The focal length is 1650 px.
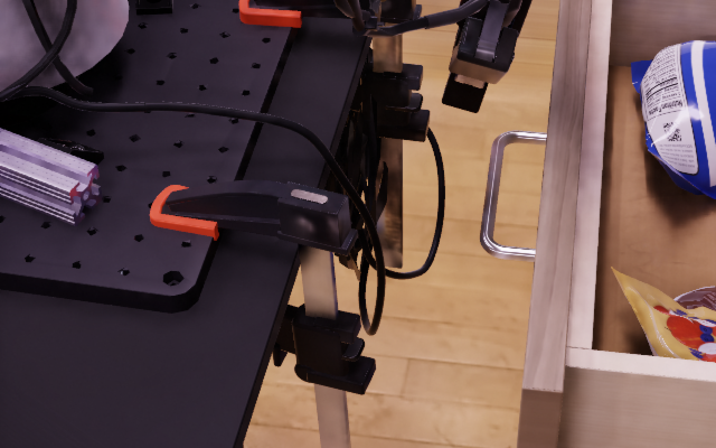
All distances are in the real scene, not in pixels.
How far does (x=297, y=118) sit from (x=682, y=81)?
0.242m

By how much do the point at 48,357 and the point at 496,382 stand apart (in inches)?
41.83

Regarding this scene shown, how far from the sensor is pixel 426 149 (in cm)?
211.2

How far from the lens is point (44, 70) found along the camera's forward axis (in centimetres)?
87.4

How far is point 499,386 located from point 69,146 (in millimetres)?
995

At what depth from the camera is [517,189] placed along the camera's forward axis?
2.055 meters

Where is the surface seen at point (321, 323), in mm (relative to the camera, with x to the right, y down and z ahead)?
(-20, 53, 885)

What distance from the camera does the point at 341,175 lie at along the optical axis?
3.013ft

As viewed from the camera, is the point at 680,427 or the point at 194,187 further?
the point at 194,187

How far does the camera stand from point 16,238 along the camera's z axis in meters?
0.859

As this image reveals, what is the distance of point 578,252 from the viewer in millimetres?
844

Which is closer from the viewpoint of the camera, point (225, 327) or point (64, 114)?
point (225, 327)

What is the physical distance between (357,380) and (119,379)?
0.510ft

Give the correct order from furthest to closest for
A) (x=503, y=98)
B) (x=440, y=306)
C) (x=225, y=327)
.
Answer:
1. (x=503, y=98)
2. (x=440, y=306)
3. (x=225, y=327)

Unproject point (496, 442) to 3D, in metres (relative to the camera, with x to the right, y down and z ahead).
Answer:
(0.148, 0.234, 1.764)

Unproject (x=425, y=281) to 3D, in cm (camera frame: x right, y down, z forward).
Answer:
(8.0, 6.8, 194.0)

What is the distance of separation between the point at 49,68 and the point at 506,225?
116.9cm

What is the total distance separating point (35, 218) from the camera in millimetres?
869

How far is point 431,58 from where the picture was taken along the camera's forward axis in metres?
2.249

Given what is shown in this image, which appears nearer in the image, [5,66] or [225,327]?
[225,327]

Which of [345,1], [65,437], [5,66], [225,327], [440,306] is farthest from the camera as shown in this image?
[440,306]

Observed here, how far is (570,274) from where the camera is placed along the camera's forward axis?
80.8 centimetres

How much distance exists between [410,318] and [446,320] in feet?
0.139
